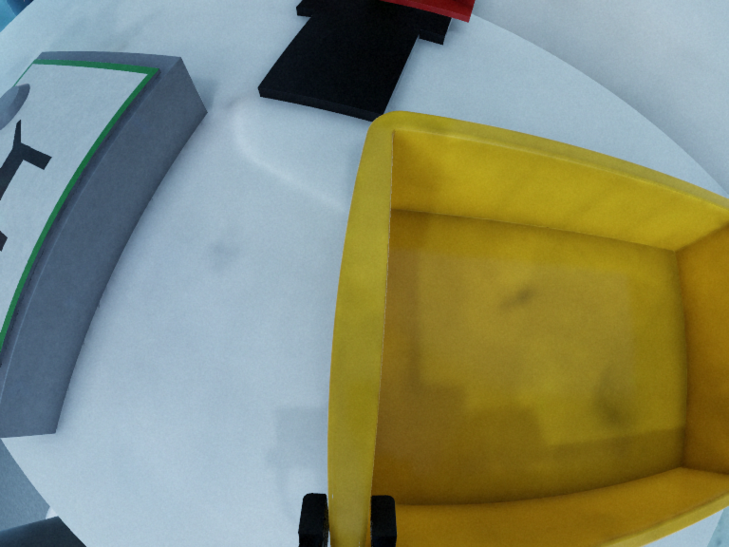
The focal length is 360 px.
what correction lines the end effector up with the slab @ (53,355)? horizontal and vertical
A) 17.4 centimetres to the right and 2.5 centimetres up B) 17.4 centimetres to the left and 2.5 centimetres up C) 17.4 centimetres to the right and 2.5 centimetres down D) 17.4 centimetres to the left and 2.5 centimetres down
B
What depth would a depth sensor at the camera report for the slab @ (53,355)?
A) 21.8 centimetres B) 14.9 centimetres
B
